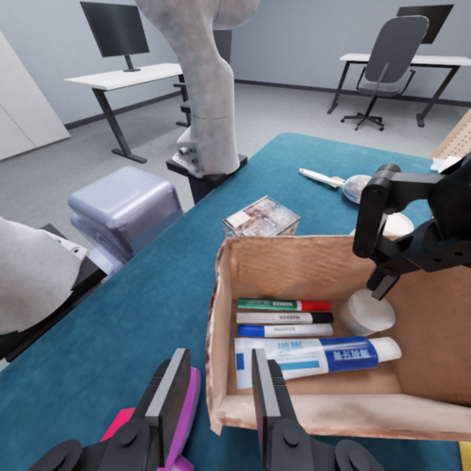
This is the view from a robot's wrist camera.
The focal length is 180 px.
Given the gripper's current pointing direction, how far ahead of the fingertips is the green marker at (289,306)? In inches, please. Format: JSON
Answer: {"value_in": 6.7}
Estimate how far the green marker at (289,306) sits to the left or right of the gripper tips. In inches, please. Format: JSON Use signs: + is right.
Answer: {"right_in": 3.6}
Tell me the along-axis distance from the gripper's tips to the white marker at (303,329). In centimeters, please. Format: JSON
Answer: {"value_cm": 14.7}
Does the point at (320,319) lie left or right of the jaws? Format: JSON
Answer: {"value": "right"}
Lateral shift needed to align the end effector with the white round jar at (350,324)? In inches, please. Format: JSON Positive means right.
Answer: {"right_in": 6.8}
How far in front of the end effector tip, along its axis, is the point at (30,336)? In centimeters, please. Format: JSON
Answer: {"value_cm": 16.1}
